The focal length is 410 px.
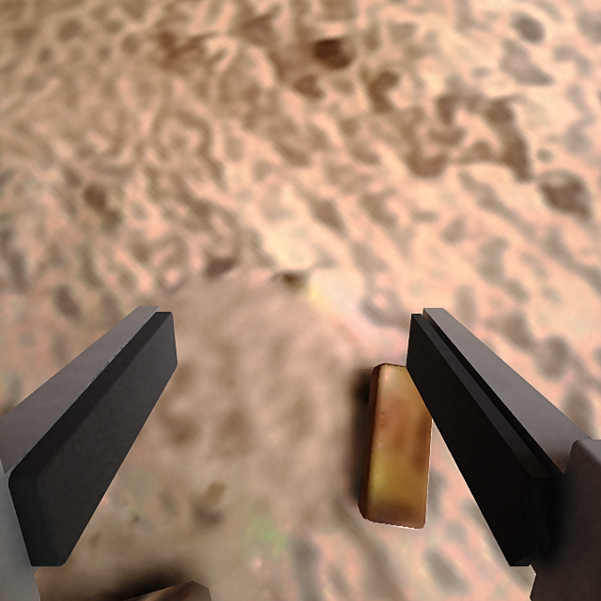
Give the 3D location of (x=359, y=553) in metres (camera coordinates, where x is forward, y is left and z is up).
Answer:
(0.145, -0.021, -0.090)

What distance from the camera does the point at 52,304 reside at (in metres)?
0.166

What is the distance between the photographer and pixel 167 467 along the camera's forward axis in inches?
5.95

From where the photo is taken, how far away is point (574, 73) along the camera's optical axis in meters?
0.198

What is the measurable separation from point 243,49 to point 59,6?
9.7 cm

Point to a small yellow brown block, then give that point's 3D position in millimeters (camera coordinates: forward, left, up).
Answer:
[394,489], at (136, -32, -63)

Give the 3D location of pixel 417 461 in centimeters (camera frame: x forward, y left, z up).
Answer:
(13.9, -4.0, -5.5)

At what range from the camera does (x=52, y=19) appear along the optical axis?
202mm

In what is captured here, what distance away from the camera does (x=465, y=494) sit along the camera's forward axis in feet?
0.492

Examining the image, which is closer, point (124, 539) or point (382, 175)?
point (124, 539)

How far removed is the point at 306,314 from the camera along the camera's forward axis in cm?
16.6

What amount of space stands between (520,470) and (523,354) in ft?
0.456

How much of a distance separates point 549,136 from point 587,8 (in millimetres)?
82

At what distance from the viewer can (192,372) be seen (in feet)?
0.525

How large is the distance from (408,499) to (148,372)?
0.348ft

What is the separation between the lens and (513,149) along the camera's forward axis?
187 millimetres

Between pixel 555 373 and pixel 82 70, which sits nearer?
pixel 555 373

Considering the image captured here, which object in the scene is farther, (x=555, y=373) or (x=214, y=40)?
(x=214, y=40)
